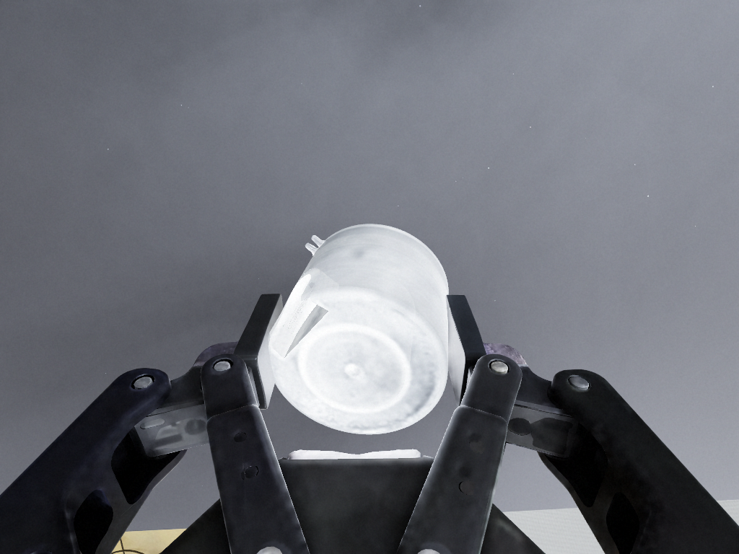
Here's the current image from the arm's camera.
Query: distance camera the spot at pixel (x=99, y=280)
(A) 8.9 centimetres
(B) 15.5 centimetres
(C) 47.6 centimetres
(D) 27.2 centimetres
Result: D
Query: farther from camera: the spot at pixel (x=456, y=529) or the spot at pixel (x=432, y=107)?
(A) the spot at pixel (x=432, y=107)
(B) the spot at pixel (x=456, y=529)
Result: A
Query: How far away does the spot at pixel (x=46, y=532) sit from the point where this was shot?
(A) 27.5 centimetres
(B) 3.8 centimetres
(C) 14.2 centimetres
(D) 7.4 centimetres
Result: D
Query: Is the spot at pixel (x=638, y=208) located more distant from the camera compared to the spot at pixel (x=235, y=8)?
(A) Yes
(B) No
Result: A
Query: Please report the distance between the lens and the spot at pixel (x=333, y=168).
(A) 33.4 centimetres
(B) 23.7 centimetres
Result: B
